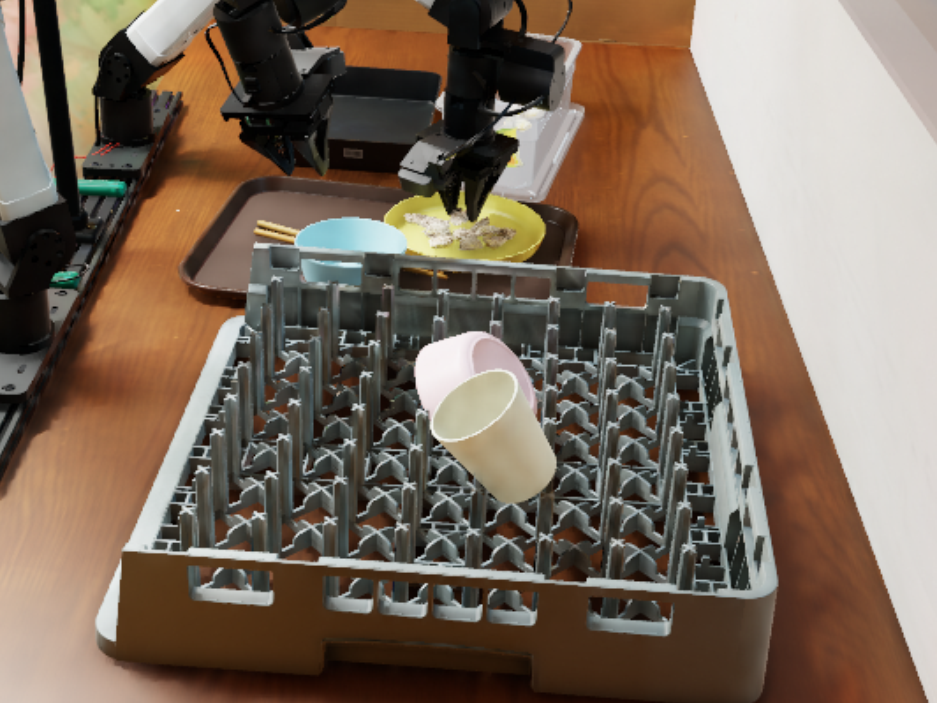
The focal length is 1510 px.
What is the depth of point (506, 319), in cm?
149.3
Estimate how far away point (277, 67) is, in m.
1.44
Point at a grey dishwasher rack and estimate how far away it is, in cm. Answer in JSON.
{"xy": [596, 339], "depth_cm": 151.4}
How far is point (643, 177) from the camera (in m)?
1.94
